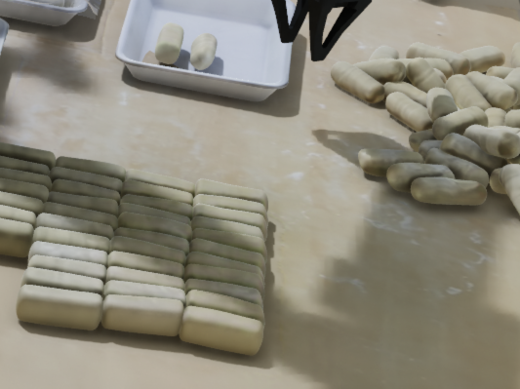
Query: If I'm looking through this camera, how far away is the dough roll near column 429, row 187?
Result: 6.2 ft
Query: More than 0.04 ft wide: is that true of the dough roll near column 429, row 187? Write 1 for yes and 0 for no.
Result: 1
